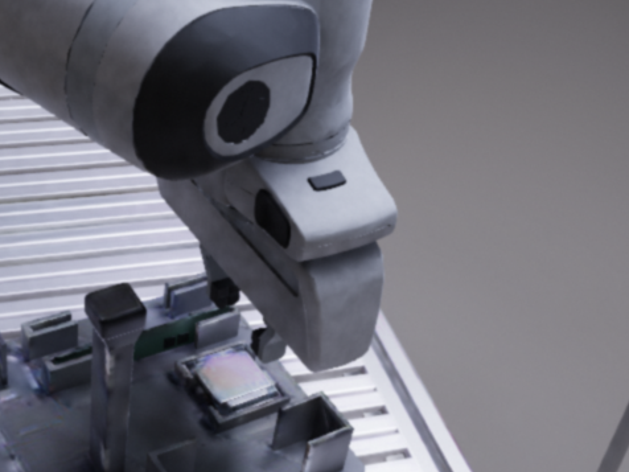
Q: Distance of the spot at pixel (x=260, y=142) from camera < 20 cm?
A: No
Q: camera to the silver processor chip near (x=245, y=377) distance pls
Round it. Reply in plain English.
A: I'd estimate 76 cm.
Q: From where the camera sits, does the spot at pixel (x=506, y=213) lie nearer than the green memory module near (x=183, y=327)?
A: No
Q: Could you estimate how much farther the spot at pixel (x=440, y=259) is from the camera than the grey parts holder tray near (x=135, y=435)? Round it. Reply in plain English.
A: Around 158 cm, I think.
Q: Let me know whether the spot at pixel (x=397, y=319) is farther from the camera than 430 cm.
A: No
